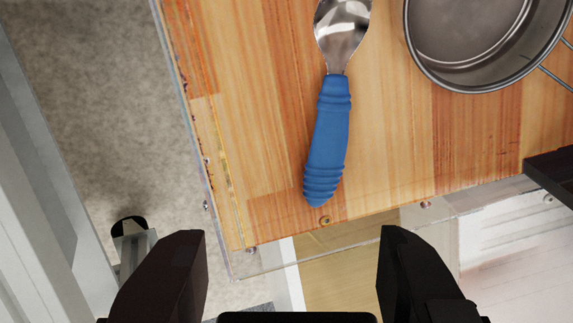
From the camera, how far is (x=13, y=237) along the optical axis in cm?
29.9

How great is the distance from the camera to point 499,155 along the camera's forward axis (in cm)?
35.3

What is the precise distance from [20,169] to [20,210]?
0.030 m

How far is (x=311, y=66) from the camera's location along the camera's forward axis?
0.296 metres

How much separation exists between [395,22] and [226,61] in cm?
9.2

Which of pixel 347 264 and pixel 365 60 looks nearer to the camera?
pixel 365 60

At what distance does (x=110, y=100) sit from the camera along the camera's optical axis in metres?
0.813

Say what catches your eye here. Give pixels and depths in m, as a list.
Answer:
- spoon (339,18): 0.286 m

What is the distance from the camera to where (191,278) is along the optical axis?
0.458 ft

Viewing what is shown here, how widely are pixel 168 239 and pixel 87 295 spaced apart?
64.7 cm

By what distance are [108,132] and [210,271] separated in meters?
0.327

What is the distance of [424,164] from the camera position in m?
0.343

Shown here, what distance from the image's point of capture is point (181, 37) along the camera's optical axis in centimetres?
27.3

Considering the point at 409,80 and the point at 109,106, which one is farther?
the point at 109,106

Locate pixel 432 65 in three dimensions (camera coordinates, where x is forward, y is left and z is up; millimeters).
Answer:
(309, -84, 55)

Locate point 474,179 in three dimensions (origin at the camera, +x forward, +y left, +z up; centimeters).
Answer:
(35.7, -12.5, -1.2)

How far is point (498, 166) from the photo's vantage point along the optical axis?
1.171 ft

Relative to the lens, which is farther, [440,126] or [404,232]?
[440,126]
